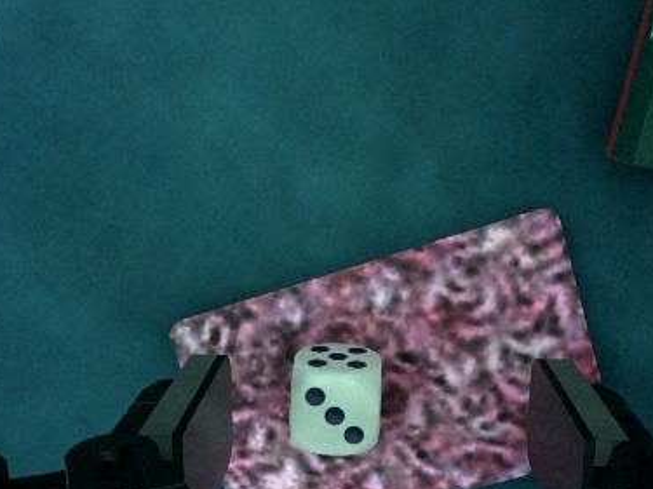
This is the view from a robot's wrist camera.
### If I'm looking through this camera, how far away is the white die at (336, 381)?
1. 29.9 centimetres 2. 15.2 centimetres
2

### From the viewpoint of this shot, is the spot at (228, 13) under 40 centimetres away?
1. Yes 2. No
1

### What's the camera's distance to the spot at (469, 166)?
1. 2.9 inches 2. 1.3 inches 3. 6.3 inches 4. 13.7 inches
3

